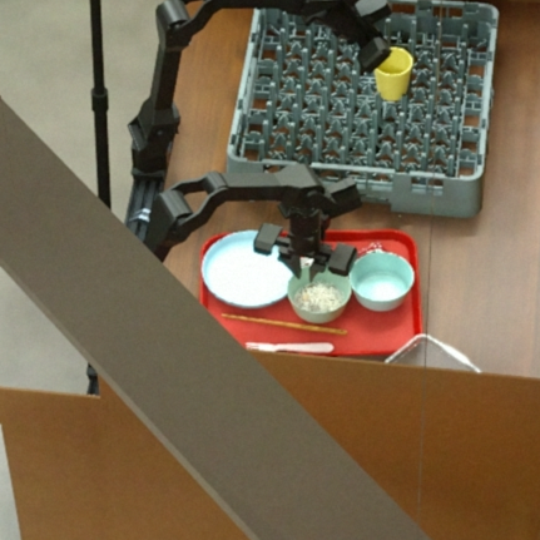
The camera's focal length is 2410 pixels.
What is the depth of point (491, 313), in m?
4.503
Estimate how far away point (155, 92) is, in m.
4.554
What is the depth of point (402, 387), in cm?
342.0
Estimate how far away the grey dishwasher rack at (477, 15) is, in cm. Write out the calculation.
Real size ≈ 50.5 cm
Edges: (239, 88), (490, 112)
Apparent size = √((490 - 239)² + (112 - 88)²) = 252 px
Distance = focal length · real size / apparent size = 2410 · 50.5 / 252 = 483.0 cm
